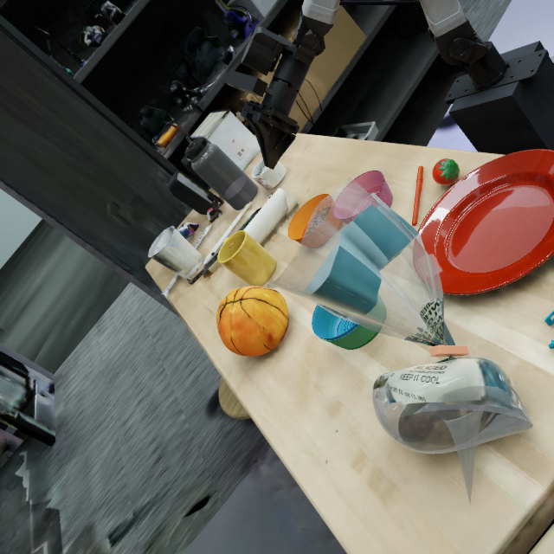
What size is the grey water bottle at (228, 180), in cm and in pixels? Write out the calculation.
True span ≈ 18.7 cm
Opposite edges: (200, 152), (249, 202)
Span in pixels = √((249 - 200)² + (202 - 152)²) = 70 px
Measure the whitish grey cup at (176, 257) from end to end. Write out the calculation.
True span ≈ 14.8 cm
Opposite edges: (156, 237), (193, 274)
Span in pixels = √((193 - 156)² + (274 - 237)²) = 52 px
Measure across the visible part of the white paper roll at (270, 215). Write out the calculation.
True span ≈ 5.3 cm
Opposite edges: (261, 207), (278, 222)
Span in pixels = √((278 - 261)² + (222 - 207)²) = 23 px
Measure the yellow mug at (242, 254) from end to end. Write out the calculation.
True span ≈ 13.3 cm
Opposite edges: (224, 240), (270, 277)
Span in pixels = √((270 - 224)² + (277 - 240)²) = 59 px
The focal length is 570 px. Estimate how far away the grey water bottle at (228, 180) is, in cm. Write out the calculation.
Depth = focal length · true span / span in pixels = 570 · 18.7 / 70 = 152.3 cm
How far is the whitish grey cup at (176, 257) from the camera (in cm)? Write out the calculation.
Depth = focal length · true span / span in pixels = 570 · 14.8 / 52 = 162.2 cm
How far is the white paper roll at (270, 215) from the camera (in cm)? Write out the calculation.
Depth = focal length · true span / span in pixels = 570 · 5.3 / 23 = 131.3 cm
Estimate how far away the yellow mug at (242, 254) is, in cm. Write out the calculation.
Depth = focal length · true span / span in pixels = 570 · 13.3 / 59 = 128.5 cm
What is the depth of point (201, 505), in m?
2.575
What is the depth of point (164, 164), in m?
2.090
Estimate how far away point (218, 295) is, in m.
1.353
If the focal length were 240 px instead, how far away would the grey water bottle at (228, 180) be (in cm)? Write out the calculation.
Depth = focal length · true span / span in pixels = 240 · 18.7 / 70 = 64.1 cm
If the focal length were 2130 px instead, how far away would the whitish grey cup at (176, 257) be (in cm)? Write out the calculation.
Depth = focal length · true span / span in pixels = 2130 · 14.8 / 52 = 606.2 cm
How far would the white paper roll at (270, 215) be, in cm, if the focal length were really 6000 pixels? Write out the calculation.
Depth = focal length · true span / span in pixels = 6000 · 5.3 / 23 = 1382.6 cm
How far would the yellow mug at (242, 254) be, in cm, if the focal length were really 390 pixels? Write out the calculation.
Depth = focal length · true span / span in pixels = 390 · 13.3 / 59 = 87.9 cm
